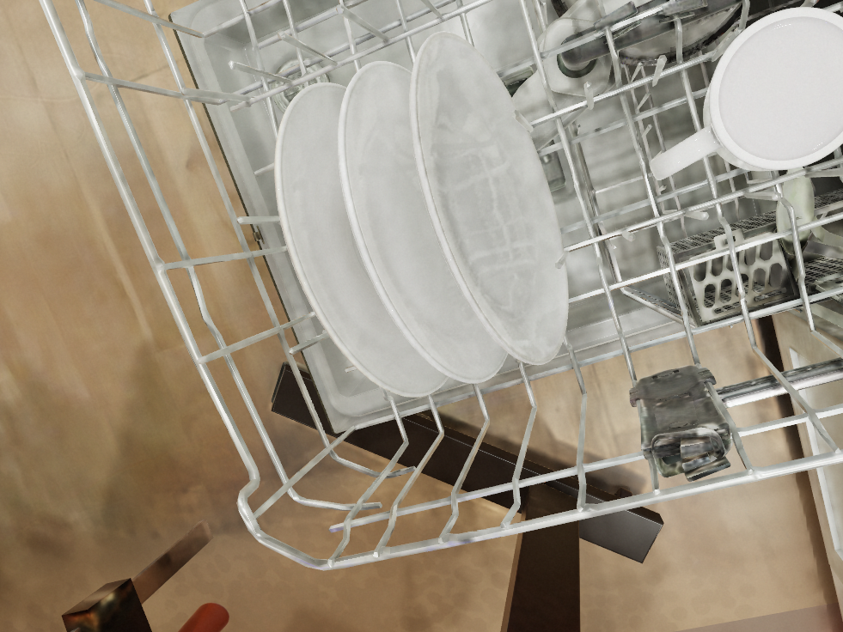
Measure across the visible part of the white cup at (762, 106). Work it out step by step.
Actual size ~ 7.7 cm
Edge pixels: (713, 73), (830, 152)
Size in pixels = sqrt((830 - 713)**2 + (152 - 73)**2) = 141 px
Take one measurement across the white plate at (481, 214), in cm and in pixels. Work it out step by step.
Actual size ~ 19.7 cm
Edge pixels: (436, 32), (540, 364)
Size in pixels = sqrt((540 - 436)**2 + (364 - 32)**2) = 348 px
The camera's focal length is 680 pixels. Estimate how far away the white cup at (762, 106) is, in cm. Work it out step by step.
Depth = focal length * actual size / size in pixels = 680 * 7.7 / 141 = 37.1 cm
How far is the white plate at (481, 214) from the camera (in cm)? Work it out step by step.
Depth = focal length * actual size / size in pixels = 680 * 19.7 / 348 = 38.5 cm
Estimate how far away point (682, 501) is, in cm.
115.6
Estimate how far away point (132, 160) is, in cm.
115.2
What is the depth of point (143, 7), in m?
1.083
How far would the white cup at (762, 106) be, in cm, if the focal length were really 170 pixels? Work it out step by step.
Depth = focal length * actual size / size in pixels = 170 * 7.7 / 141 = 9.3 cm
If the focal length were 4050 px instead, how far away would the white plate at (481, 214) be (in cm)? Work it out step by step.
Depth = focal length * actual size / size in pixels = 4050 * 19.7 / 348 = 229.3 cm
